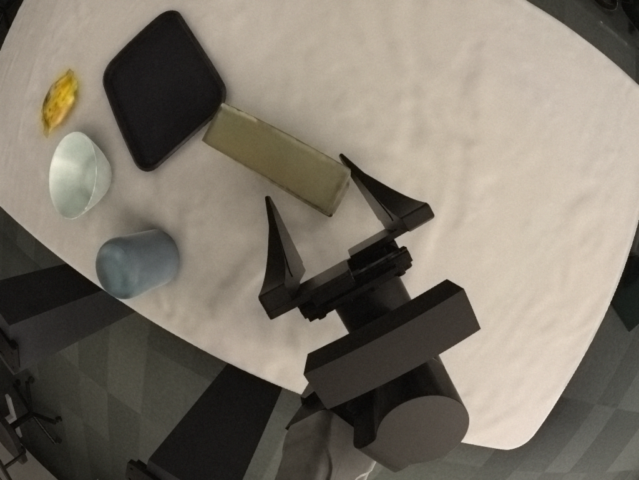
The blue grey cylinder at (143, 260) lies at roughly 11in from the camera.
Measured from the camera, the black rectangular tray at (164, 92) is 13in away.
The distance from the camera to the pale green bowl at (88, 170) is 14in.
The scene depth at the yellow snack packet at (66, 86) is 13in.
The range from the camera to the tall rectangular box at (244, 134) is 9in.
Pixel (131, 189) lies at roughly 14in from the camera.
